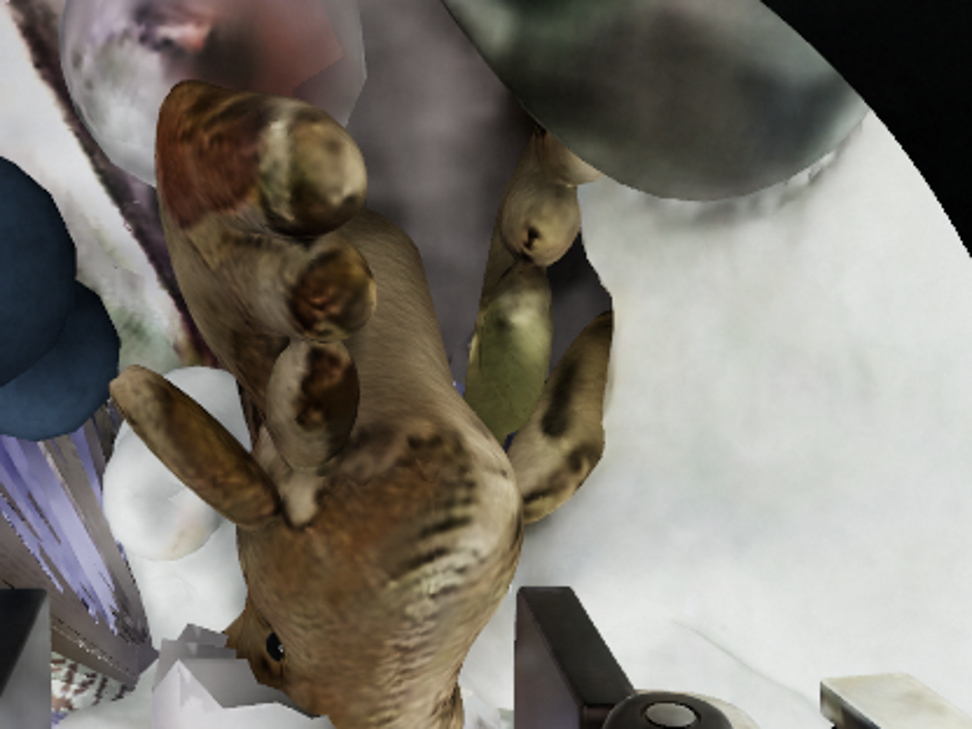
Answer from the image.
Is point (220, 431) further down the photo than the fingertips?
nope
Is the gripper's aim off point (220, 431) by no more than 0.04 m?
yep
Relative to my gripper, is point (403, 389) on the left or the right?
right
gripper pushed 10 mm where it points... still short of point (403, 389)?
yep
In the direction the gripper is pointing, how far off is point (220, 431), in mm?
about 7 mm
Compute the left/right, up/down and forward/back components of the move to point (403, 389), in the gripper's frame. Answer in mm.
right by 18 mm / up by 30 mm / forward by 24 mm
